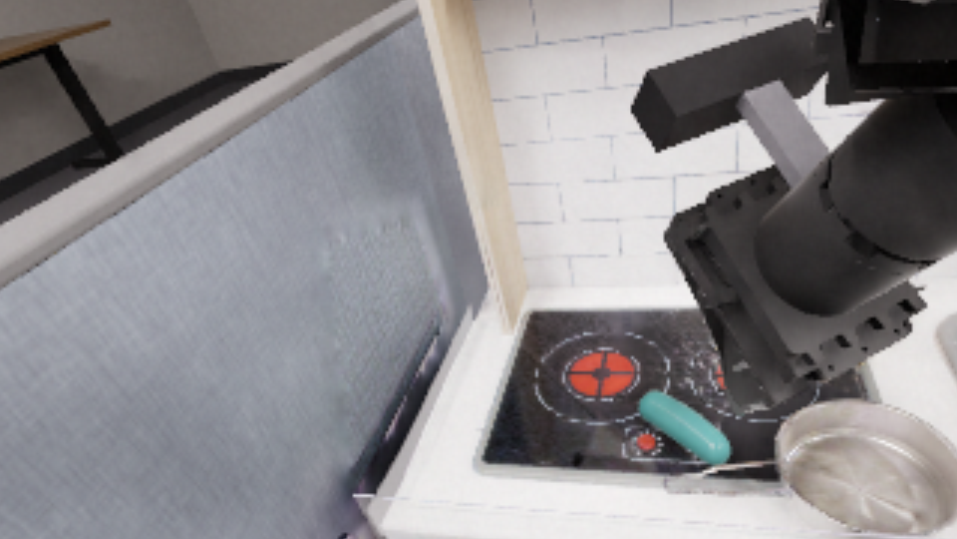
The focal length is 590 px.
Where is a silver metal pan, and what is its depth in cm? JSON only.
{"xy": [889, 468], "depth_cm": 36.2}
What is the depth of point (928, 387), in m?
0.413
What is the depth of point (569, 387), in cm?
46.6
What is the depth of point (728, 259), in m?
0.264
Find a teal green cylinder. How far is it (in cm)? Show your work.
Position in the image: (707, 447)
Edge pixels: (643, 396), (729, 458)
Span in pixels = sqrt((729 - 643)**2 + (458 - 396)**2) = 106 px
True span ~ 6.9 cm
Distance from the camera = focal length * true span / span in pixels = 590 * 6.9 / 106 = 38.4 cm
